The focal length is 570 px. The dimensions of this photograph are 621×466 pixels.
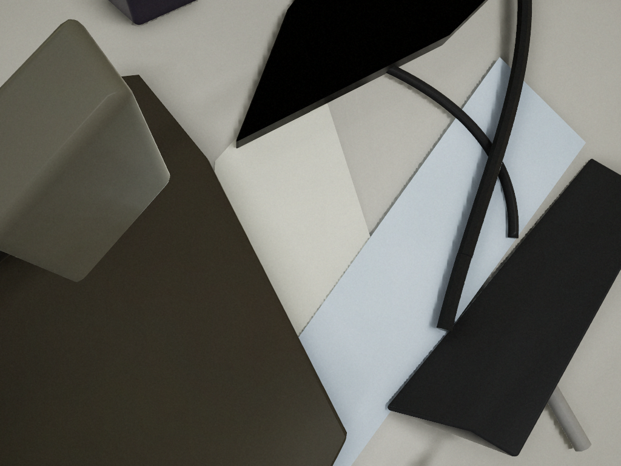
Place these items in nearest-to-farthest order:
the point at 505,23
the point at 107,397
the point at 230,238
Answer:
the point at 107,397
the point at 230,238
the point at 505,23

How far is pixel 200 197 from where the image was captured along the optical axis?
0.23 metres

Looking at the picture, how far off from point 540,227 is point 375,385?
4.12 inches

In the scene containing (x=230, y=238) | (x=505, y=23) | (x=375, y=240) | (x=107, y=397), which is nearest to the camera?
(x=107, y=397)

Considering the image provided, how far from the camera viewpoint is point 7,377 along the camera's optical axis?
0.640 feet

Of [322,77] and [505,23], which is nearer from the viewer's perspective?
[322,77]

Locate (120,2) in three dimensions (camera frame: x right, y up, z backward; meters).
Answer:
(-0.082, 0.100, -0.245)

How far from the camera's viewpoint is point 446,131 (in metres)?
0.26

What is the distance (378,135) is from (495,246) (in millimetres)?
74

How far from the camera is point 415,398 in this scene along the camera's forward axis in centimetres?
23.1

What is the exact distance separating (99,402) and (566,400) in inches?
7.73

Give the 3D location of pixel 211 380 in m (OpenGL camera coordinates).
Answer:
(-0.037, -0.055, -0.209)

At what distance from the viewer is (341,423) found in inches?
8.55

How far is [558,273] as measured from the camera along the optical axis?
238 mm

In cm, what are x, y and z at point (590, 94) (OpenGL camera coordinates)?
(14.0, 6.9, -28.2)

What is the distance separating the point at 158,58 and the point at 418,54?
0.395 feet

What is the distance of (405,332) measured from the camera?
0.25 metres

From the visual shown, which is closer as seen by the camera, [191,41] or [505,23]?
[191,41]

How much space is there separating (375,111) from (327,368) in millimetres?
119

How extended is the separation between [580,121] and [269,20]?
0.521 ft

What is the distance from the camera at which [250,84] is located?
26.0 centimetres

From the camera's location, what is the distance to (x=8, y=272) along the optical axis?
0.672ft
